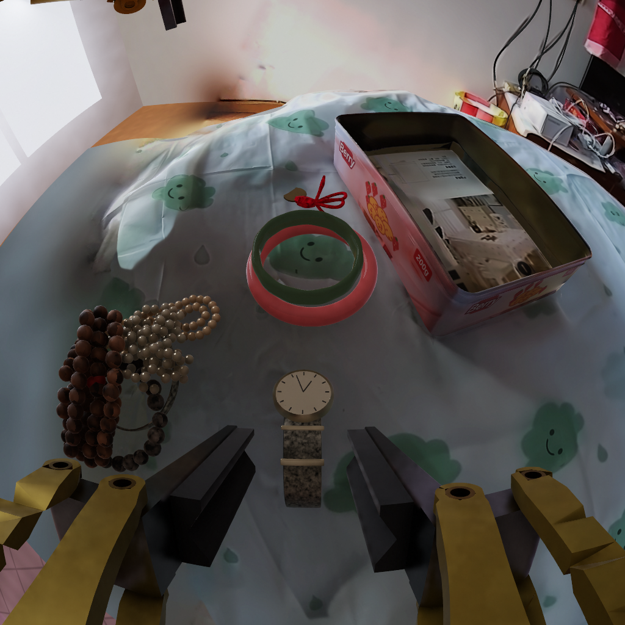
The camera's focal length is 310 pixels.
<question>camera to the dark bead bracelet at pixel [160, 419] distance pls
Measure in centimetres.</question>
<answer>Approximately 14.2 centimetres.</answer>
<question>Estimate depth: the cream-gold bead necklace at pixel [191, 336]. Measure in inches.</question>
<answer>Depth: 7.0 inches.</answer>
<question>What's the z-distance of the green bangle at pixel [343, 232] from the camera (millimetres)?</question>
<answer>Estimated at 200 millimetres.</answer>
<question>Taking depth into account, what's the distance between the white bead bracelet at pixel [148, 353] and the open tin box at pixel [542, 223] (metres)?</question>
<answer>I get 0.305 metres.</answer>
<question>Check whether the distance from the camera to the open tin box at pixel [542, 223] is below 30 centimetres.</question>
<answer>Yes.</answer>
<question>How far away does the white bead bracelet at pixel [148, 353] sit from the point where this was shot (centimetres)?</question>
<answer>14.4 centimetres from the camera.</answer>
